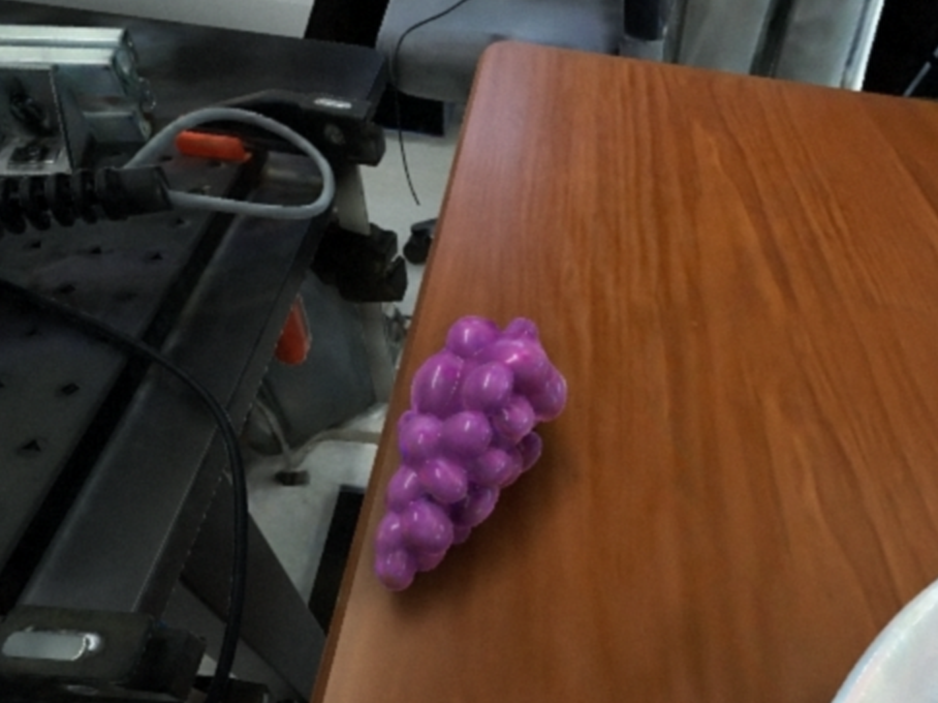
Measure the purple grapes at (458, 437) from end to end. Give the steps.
Physical size ≈ 6.7 cm
Edges: (374, 546), (538, 336)
Apparent size = √((538 - 374)² + (546 - 336)²) = 266 px
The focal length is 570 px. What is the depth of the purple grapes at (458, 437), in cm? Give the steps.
Distance = focal length · physical size / apparent size = 570 · 6.7 / 266 = 14.4 cm
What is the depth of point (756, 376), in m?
0.210
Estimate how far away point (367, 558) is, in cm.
15.3
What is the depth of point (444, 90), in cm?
85.4
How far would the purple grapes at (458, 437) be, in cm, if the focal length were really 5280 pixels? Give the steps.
Distance = focal length · physical size / apparent size = 5280 · 6.7 / 266 = 133.0 cm
